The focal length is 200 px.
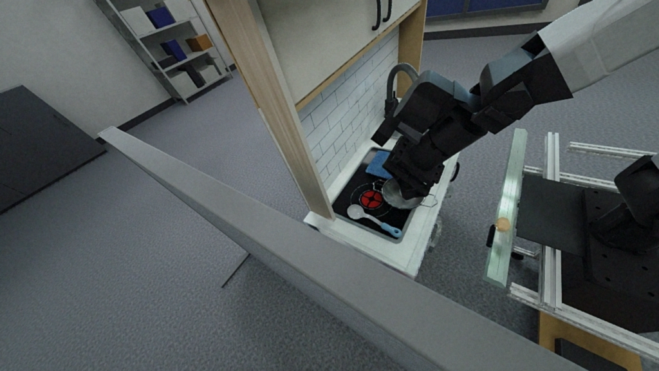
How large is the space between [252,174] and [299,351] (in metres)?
1.309

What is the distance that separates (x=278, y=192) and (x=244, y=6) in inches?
53.82

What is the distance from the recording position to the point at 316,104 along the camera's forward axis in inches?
16.53

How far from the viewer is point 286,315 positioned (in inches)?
37.48

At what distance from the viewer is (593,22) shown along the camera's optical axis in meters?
0.165

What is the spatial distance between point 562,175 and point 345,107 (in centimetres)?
53.7

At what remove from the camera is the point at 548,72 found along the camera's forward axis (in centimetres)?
19.0

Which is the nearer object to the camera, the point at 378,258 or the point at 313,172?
the point at 313,172

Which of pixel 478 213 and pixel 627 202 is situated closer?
pixel 627 202

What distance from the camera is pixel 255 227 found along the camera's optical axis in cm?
23.3

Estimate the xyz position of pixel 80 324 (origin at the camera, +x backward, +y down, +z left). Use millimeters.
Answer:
(-1148, 807, 1445)

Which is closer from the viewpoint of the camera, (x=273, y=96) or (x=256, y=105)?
(x=273, y=96)

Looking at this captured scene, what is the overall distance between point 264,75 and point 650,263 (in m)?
0.620

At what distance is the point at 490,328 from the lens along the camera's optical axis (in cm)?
13.4

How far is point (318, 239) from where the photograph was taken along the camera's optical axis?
204mm

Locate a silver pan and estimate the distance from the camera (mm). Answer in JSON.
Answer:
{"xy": [389, 189], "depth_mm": 496}

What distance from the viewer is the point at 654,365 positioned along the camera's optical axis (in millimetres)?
635

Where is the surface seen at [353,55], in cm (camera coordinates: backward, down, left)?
(-37.0, -24.3, -4.5)
